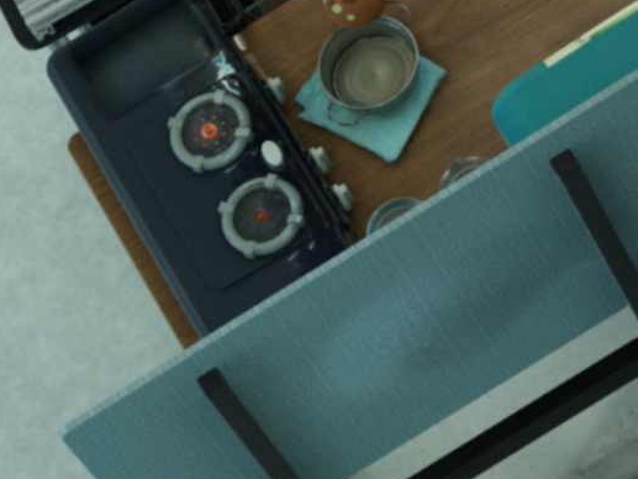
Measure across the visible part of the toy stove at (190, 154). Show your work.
Physical size ≈ 18.4 cm
Opposite edges: (118, 197), (283, 101)
Size in pixels = sqrt((283 - 118)^2 + (197 - 101)^2) = 191 px
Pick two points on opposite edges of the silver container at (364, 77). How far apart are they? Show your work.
Physical size ≈ 9.9 cm
Opposite edges: (318, 75), (418, 51)
Size in pixels = sqrt((418 - 318)^2 + (75 - 51)^2) = 103 px
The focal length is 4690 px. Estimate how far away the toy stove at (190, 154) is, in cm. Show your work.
Depth = focal length * physical size / size in pixels = 4690 * 18.4 / 191 = 451.8 cm
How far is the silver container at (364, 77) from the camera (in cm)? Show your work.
Depth = focal length * physical size / size in pixels = 4690 * 9.9 / 103 = 450.8 cm
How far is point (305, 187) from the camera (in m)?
4.44
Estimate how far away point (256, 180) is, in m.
4.45
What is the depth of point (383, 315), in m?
4.27
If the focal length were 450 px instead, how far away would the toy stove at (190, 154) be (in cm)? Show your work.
Depth = focal length * physical size / size in pixels = 450 * 18.4 / 191 = 43.4 cm
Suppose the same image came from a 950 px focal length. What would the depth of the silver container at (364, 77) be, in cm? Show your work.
Depth = focal length * physical size / size in pixels = 950 * 9.9 / 103 = 91.3 cm
